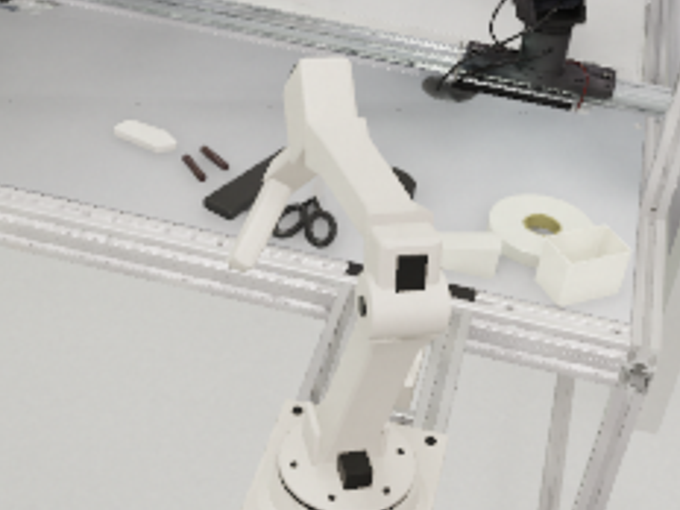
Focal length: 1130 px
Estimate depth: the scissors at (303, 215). Approx. 3.9 feet.
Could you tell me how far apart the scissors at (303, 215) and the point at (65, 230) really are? Approx. 0.8 feet.
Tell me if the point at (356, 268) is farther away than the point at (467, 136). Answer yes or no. No.
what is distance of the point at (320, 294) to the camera Approx. 3.7 feet.
